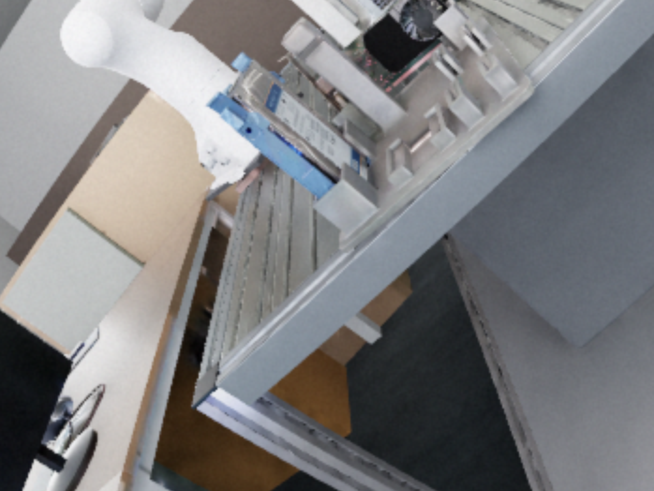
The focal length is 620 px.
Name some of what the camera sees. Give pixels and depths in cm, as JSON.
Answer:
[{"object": "grey parts holder", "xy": [486, 75], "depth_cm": 44.6}]

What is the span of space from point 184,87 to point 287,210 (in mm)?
346

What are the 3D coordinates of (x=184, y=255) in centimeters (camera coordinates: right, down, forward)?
(-34.3, 2.6, 147.8)

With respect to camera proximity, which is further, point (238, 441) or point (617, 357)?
point (238, 441)

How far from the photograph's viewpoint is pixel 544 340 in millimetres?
1244

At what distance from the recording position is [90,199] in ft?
5.91

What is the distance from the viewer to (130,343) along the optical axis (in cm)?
136.4

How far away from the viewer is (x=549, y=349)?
3.983 ft

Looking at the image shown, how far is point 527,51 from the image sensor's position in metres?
0.49

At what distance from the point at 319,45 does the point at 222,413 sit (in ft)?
1.20

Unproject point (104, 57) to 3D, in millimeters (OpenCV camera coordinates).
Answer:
(-338, -281, 871)

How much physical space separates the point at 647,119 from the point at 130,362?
1.09 metres

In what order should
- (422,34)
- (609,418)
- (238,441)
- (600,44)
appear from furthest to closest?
(238,441) > (609,418) > (422,34) > (600,44)

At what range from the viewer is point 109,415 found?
1.13 metres

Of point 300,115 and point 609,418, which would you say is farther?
point 609,418

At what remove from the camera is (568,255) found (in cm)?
103.0

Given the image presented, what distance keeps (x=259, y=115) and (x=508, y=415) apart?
0.94 metres

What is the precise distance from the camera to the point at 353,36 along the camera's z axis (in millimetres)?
754
